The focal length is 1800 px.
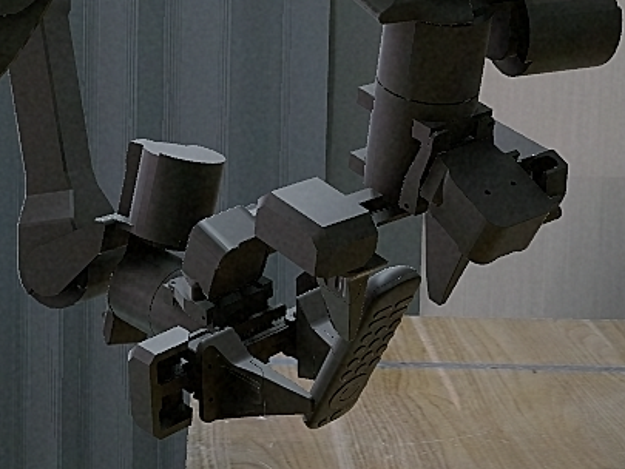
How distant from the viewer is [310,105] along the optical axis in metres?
2.942

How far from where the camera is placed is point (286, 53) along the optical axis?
2.938 metres

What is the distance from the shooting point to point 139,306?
1.215 m

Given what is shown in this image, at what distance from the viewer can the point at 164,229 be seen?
120.7cm

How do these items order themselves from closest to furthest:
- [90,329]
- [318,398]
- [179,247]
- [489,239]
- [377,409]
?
[489,239]
[318,398]
[179,247]
[377,409]
[90,329]

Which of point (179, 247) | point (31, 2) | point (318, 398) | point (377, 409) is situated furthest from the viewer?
point (377, 409)

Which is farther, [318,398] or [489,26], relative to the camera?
[318,398]

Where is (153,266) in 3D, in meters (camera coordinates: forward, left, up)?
(1.222, 0.108, -0.022)

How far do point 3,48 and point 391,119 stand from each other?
0.238m

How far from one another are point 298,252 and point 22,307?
6.798 feet

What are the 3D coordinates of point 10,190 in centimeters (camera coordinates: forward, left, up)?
(292.9, 49.6, 7.2)

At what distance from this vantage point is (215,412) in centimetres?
114.6

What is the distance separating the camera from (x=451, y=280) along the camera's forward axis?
3.517ft

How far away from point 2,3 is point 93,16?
83.22 inches

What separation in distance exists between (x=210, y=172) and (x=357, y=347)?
19.8 centimetres

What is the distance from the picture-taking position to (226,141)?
9.574 feet

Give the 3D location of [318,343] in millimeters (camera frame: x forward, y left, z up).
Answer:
(1165, -4, -70)

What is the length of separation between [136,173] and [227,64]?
168.6 cm

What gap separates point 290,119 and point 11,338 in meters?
0.589

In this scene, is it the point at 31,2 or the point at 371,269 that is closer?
the point at 31,2

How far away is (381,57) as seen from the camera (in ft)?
3.192

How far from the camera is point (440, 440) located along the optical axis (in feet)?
4.536
